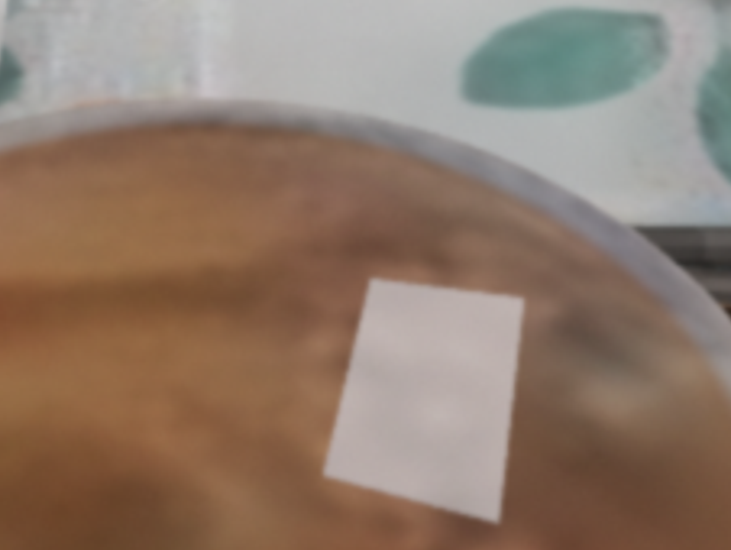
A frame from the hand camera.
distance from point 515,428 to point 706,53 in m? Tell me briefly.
Looks like 0.239m.

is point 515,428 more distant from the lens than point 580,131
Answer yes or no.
No.

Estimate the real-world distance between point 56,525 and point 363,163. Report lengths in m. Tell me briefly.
Estimated: 0.043m.

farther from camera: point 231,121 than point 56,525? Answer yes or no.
Yes.

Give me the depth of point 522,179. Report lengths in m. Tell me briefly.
Point 522,179 sits about 0.153m away.

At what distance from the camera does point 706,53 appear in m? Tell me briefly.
0.361m.

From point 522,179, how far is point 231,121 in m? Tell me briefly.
0.024m

